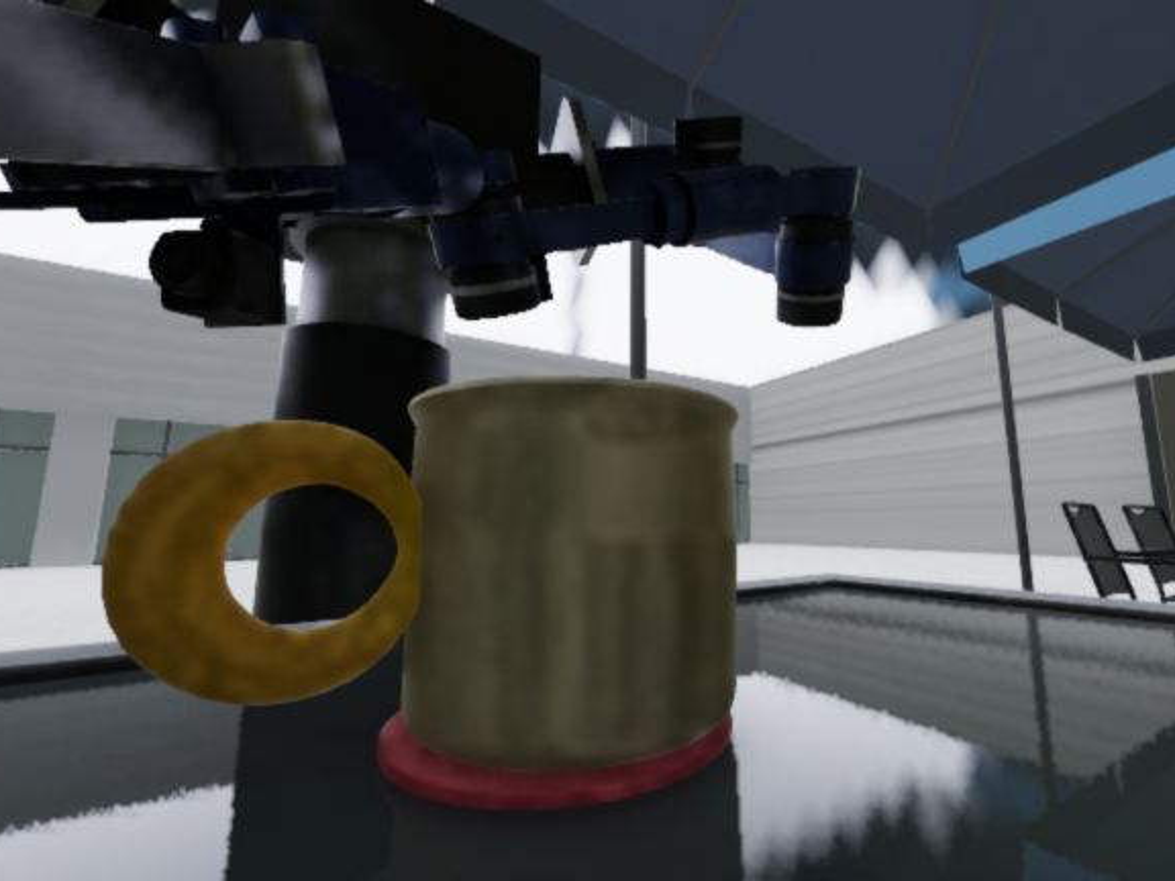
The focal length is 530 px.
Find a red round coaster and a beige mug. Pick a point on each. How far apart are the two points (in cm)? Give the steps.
Red round coaster: pixel (394, 743), depth ~ 11.9 cm
Beige mug: pixel (619, 565), depth ~ 10.8 cm
Offset across the image ~ 6.7 cm
Depth offset = 11.9 - 10.8 = 1.1 cm
Straight-line distance = sqrt(offset across the image**2 + depth offset**2) = sqrt(6.7**2 + 1.1**2) = 6.8 cm
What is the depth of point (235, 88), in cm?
10.8
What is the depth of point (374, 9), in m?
0.525
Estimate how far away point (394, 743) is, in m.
0.119
